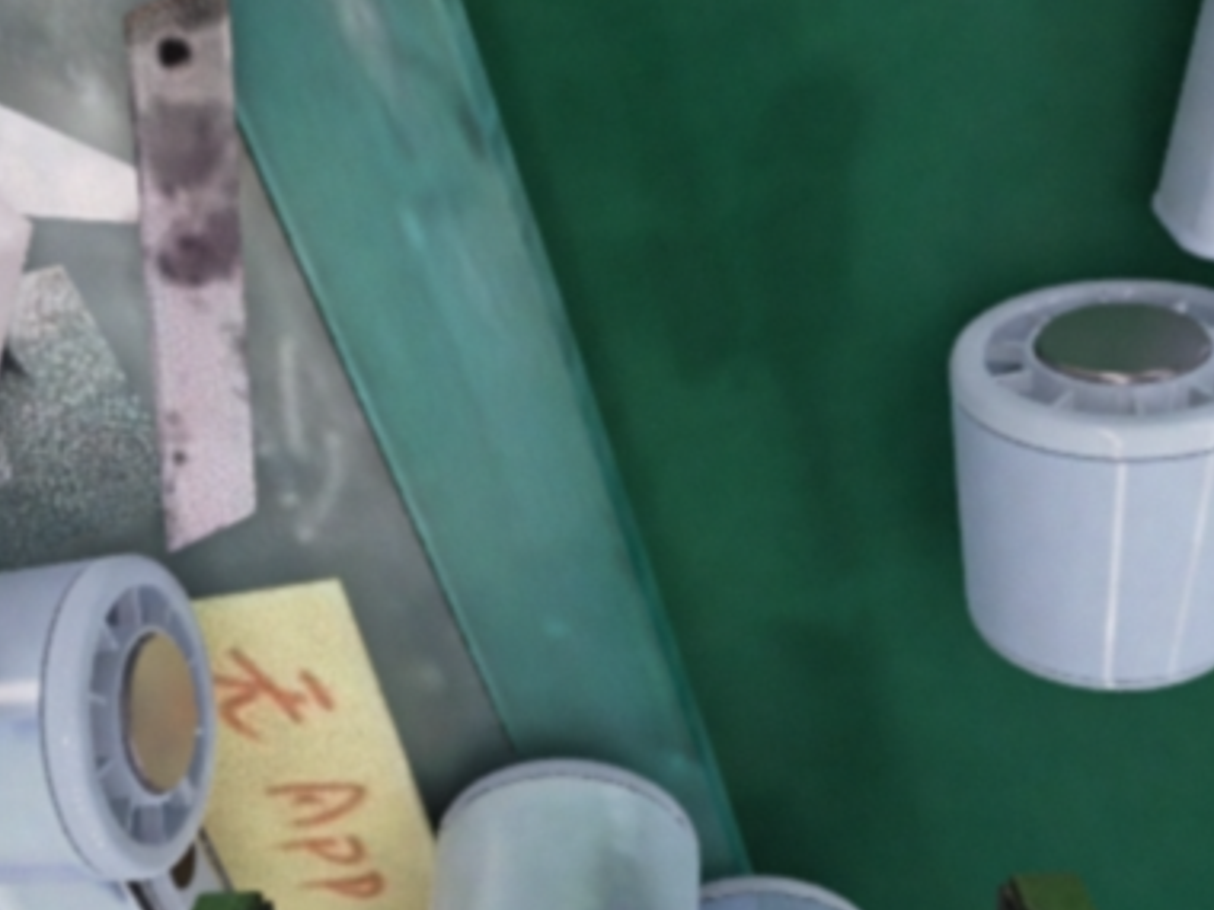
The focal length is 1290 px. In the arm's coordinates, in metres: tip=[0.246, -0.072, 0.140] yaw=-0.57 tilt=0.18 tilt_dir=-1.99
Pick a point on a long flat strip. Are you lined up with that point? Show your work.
Long flat strip: pixel (183, 78)
Spot straight below the gripper: (610, 414)
Error right in the picture ~ -0.067 m
Error up in the picture ~ 0.075 m
Picture right, in the arm's axes = (cos(yaw), sin(yaw)) = (cos(-0.57), sin(-0.57)) = (0.842, -0.540)
Picture up, in the arm's axes = (-sin(yaw), cos(yaw)) = (0.540, 0.842)
Move = error right * picture right + error up * picture up = -0.067 * (0.842, -0.540) + 0.075 * (0.540, 0.842) = (-0.016, 0.099) m
Target = tip + move = (0.246, -0.072) + (-0.016, 0.099) = (0.230, 0.027) m
Distance to move = sqrt((-0.016)**2 + 0.099**2) = 0.100 m
Lined up (within 0.02 m)? 0.100 >= 0.02, so no
